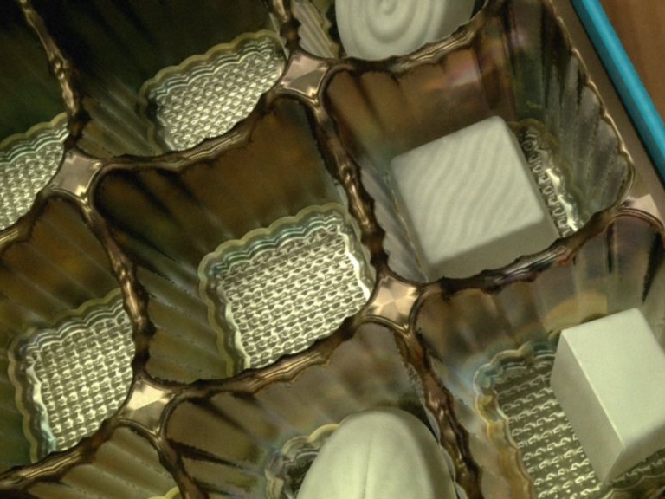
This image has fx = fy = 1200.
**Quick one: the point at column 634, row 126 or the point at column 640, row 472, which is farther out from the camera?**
point at column 640, row 472

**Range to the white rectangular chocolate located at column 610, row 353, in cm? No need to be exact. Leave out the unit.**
19

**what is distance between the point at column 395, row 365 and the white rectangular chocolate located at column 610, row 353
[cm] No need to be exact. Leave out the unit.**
4

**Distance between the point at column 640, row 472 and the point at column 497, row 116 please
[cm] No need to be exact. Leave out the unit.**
7

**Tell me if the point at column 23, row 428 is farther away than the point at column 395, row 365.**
yes

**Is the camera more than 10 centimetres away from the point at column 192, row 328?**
yes

